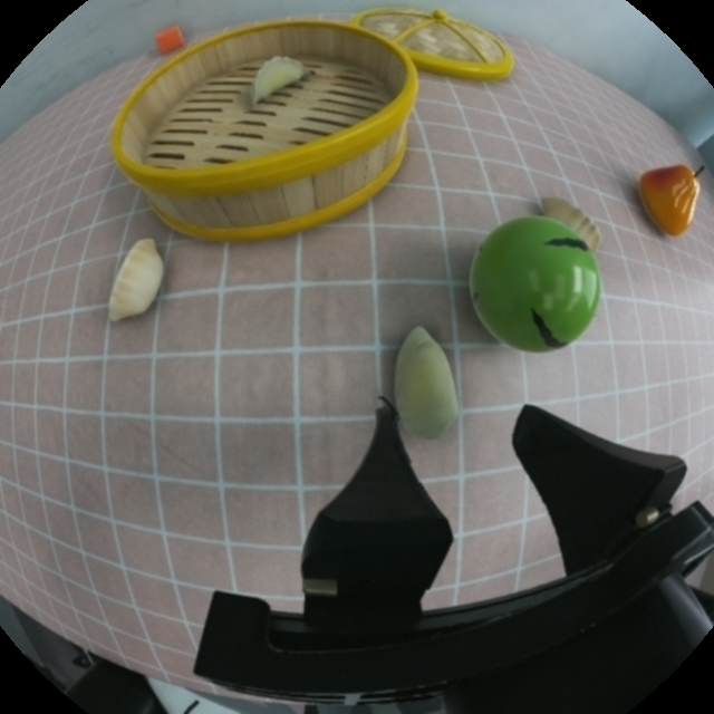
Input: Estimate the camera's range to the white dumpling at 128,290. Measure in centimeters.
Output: about 15.0 centimeters
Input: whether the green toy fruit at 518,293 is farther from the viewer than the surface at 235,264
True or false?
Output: false
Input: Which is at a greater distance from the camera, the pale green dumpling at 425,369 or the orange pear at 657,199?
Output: the orange pear
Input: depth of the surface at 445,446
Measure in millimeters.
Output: about 168 millimeters
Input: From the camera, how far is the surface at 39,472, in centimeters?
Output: about 14.6 centimeters
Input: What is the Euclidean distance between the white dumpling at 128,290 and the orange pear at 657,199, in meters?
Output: about 0.477 meters
